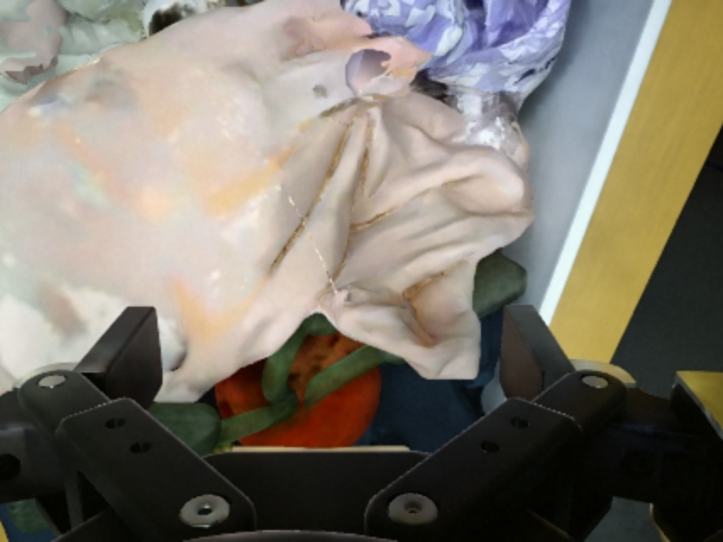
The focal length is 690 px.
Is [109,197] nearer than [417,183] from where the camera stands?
Yes

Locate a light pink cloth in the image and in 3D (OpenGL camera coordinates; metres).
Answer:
(231, 202), at (-0.045, 0.024, -0.239)

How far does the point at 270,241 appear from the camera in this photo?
0.784 feet

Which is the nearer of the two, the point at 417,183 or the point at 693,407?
the point at 693,407

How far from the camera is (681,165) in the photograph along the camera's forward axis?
1.381 ft

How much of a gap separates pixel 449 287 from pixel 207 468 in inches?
6.25

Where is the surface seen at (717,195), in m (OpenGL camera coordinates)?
(0.613, 0.130, -1.196)

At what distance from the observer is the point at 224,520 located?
0.273 feet

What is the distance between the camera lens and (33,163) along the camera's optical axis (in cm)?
22.6

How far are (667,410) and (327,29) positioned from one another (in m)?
0.201

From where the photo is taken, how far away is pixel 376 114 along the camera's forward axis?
26.7cm

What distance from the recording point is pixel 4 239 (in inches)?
9.30

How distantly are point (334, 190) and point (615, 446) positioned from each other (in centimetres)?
15.6

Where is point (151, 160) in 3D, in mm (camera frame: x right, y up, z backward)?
(-74, 39, -242)

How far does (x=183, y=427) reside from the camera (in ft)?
0.795

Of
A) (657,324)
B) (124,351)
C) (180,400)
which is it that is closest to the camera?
(124,351)

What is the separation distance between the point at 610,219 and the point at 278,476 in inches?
14.71

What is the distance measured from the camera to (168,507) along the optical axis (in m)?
0.085
